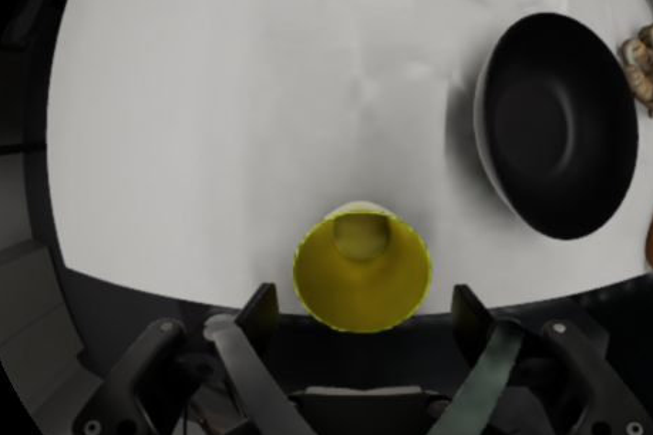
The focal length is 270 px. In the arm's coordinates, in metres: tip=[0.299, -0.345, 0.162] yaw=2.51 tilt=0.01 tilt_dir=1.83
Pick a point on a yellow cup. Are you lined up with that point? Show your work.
Yellow cup: at (381, 267)
Going straight down, the gripper lands at: (361, 234)
Error right in the image ≈ 0.015 m
Error up in the image ≈ -0.021 m
Image right, in the arm's axes = (cos(yaw), sin(yaw)) = (cos(2.51), sin(2.51)) = (-0.807, 0.590)
Image up, in the arm's axes = (-sin(yaw), cos(yaw)) = (-0.590, -0.807)
Move = error right * image right + error up * image up = 0.015 * (-0.807, 0.590) + (-0.021) * (-0.590, -0.807) = (0.000, 0.026) m
New position = tip + move = (0.299, -0.345) + (0.000, 0.026) = (0.299, -0.319) m
Length of the move = sqrt(0.000^2 + 0.026^2) = 0.026 m
Lined up (within 0.02 m)? 0.026 >= 0.02, so no
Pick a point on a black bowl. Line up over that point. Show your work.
Black bowl: at (551, 154)
Going straight down, the gripper lands at: (361, 234)
Error right in the image ≈ 0.179 m
Error up in the image ≈ 0.073 m
Image right, in the arm's axes = (cos(yaw), sin(yaw)) = (cos(2.51), sin(2.51)) = (-0.807, 0.590)
Image up, in the arm's axes = (-sin(yaw), cos(yaw)) = (-0.590, -0.807)
Move = error right * image right + error up * image up = 0.179 * (-0.807, 0.590) + 0.073 * (-0.590, -0.807) = (-0.188, 0.047) m
New position = tip + move = (0.299, -0.345) + (-0.188, 0.047) = (0.111, -0.298) m
Length of the move = sqrt((-0.188)^2 + 0.047^2) = 0.194 m
Already lined up (within 0.02 m)? 0.194 >= 0.02, so no
